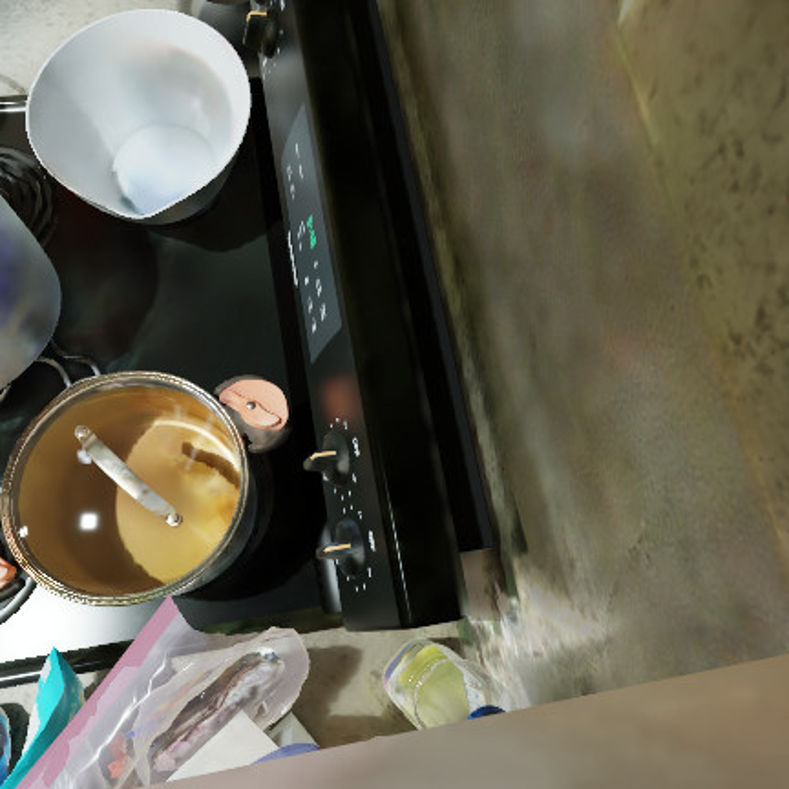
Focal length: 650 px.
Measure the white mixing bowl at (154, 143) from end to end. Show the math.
Real size ≈ 25.8 cm
Edges: (92, 204), (187, 14)
Size in the image = √((187 - 92)² + (204 - 14)²) = 212 px
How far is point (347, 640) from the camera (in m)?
0.768
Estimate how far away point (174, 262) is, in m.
0.853
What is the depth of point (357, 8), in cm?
71.6
